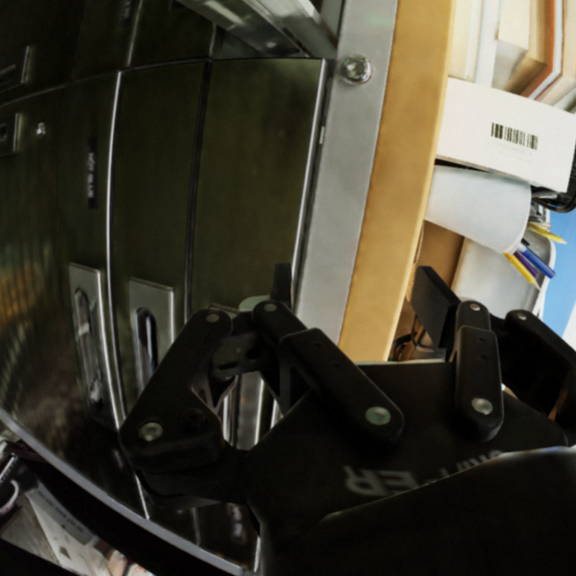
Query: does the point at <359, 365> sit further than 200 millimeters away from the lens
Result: no
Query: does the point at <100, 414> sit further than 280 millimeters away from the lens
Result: yes
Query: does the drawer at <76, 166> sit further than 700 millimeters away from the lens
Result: no
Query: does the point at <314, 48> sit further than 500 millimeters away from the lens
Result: no
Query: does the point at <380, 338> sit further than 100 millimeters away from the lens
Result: yes
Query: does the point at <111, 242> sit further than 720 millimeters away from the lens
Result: no
